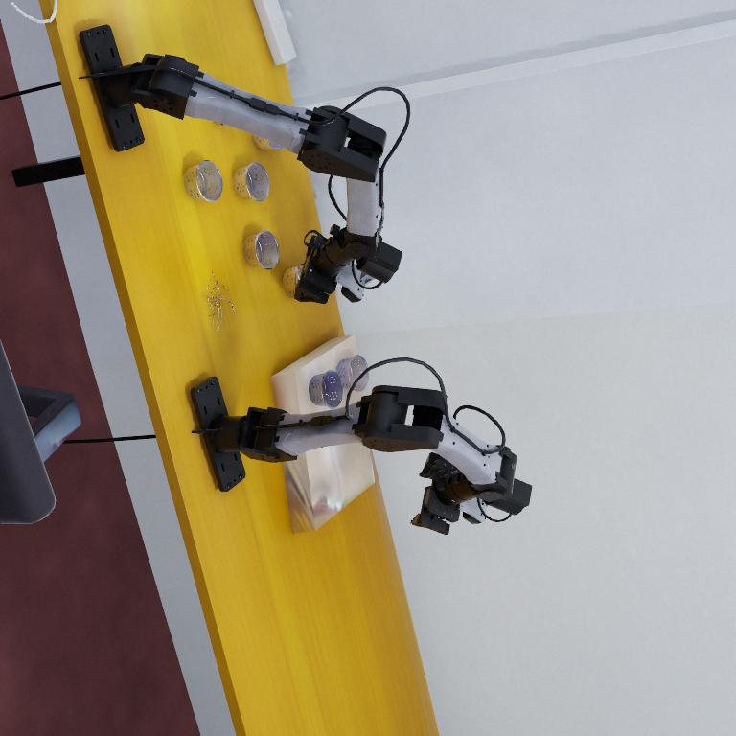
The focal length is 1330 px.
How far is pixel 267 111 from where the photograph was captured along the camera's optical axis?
2118mm

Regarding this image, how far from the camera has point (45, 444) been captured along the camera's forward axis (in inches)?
87.24

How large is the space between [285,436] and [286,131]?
1.667 ft

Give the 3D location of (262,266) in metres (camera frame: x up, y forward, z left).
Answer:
(0.187, 2.465, 0.196)

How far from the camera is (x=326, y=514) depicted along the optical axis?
8.401 ft

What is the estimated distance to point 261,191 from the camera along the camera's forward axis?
250.0cm

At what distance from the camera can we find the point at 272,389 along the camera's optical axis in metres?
2.53

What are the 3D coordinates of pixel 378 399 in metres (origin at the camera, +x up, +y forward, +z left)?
(-0.050, 2.123, -0.016)

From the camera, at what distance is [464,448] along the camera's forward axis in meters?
2.15

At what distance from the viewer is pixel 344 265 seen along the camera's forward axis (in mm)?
2457

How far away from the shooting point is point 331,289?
98.17 inches

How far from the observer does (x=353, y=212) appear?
2288 mm

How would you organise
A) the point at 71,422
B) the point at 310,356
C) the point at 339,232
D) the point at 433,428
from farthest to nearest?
the point at 310,356, the point at 339,232, the point at 71,422, the point at 433,428

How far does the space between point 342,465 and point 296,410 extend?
0.17 metres

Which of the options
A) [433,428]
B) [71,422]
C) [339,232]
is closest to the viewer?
[433,428]

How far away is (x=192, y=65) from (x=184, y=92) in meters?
0.05

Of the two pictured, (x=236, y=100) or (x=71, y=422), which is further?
(x=71, y=422)

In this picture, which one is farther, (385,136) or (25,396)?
(25,396)

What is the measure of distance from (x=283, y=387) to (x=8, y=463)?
0.88 metres

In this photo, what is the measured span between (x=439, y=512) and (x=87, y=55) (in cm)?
98.3

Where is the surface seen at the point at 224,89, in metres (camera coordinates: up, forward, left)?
(0.444, 2.125, 0.229)

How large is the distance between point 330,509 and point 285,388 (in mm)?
255

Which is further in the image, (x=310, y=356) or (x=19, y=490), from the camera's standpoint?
(x=310, y=356)
